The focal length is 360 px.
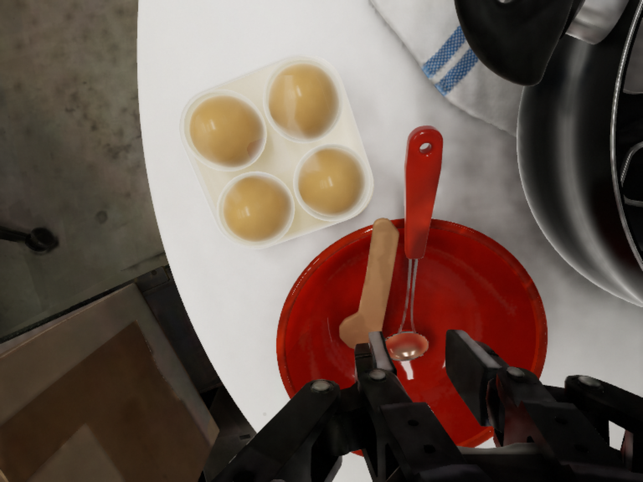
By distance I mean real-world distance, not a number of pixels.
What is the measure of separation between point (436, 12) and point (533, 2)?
0.109m

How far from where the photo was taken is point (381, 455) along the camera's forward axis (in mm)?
91

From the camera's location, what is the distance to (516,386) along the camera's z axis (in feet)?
0.351

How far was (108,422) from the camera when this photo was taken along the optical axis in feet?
1.224

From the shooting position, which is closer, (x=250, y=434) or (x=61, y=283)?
(x=250, y=434)

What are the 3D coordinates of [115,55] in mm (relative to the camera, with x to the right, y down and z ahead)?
(-508, -458, 888)

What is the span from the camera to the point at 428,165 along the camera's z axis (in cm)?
17.1

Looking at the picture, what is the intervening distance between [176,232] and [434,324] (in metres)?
0.203

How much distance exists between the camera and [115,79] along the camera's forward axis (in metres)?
0.900

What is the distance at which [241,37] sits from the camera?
23.5 cm

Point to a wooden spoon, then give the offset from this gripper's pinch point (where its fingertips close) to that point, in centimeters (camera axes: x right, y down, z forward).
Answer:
(360,325), offset (-1.4, 1.0, 9.3)

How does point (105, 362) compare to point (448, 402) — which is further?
point (105, 362)

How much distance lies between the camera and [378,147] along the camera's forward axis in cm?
24.6

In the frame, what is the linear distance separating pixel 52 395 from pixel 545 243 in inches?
17.19

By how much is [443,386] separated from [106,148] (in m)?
1.001

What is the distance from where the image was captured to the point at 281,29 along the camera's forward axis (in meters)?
0.233

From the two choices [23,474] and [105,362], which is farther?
[105,362]

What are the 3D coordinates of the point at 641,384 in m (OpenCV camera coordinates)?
(0.246, 0.110, 0.276)
